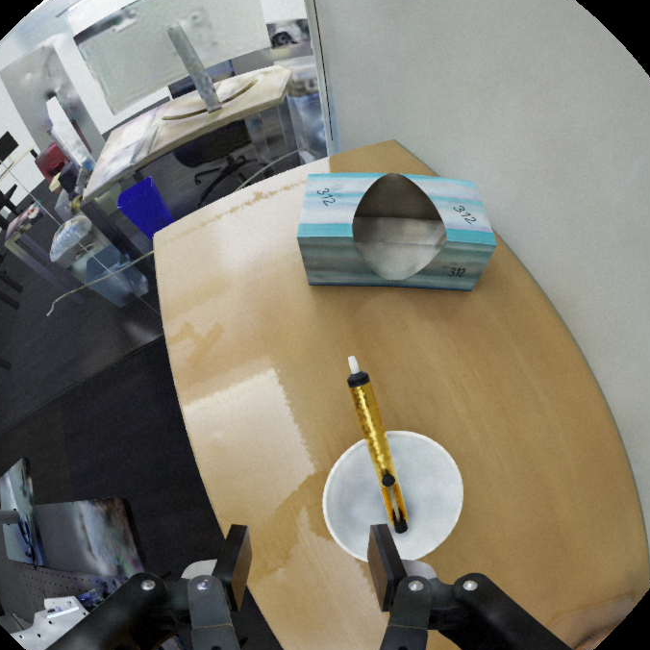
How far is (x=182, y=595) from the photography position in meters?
0.059

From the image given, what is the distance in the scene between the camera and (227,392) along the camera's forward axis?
34.4 centimetres

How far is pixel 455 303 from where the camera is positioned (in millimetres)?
366

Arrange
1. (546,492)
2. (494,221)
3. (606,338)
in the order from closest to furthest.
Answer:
(546,492) < (606,338) < (494,221)

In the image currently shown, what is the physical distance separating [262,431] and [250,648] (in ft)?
4.295

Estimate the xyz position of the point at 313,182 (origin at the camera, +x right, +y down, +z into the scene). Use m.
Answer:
(-0.013, -0.184, 0.348)

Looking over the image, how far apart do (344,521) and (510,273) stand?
39.7cm

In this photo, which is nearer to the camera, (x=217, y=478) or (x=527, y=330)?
(x=217, y=478)

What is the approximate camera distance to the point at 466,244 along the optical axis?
0.953 feet

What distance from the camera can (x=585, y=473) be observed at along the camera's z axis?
0.246 metres

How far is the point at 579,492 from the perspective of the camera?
237 mm

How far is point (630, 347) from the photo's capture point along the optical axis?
0.774 ft

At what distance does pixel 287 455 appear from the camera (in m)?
0.307

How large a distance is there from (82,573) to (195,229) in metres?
0.721

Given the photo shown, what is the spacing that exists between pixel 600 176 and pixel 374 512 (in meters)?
0.456

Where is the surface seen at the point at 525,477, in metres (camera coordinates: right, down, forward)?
(0.245, 0.180, 0.263)

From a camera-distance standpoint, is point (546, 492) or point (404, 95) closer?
point (546, 492)
